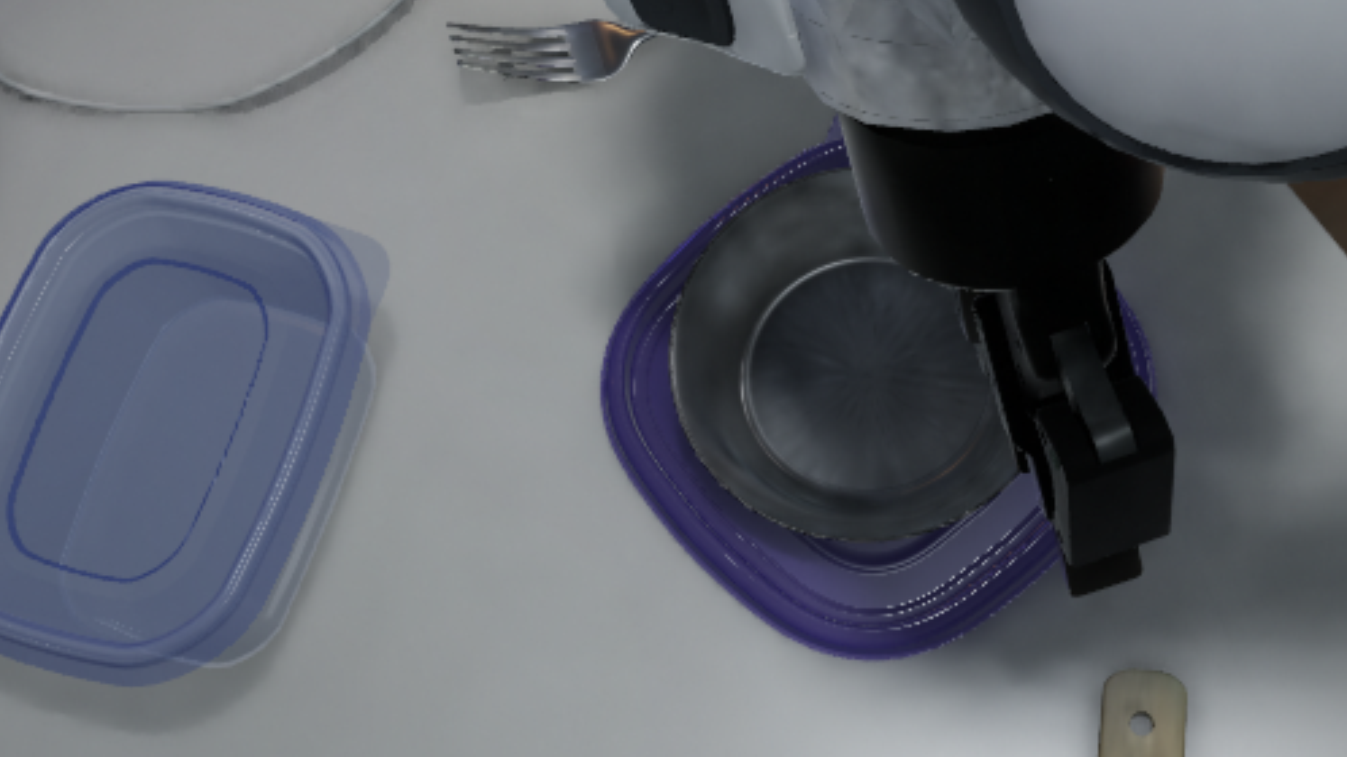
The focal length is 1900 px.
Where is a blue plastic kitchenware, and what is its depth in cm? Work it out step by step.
Position in the image: (198, 350)
Opposite edges: (41, 667), (251, 194)
Span in the image = √((251 - 41)² + (667 - 194)²) = 518 px
Actual span ≈ 15.9 cm
Depth = focal length · actual span / span in the image = 1900 · 15.9 / 518 = 58.3 cm
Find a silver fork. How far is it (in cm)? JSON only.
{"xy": [604, 58], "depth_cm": 71.0}
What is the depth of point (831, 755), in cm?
61.4
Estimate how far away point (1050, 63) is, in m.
0.27
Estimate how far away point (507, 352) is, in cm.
67.2
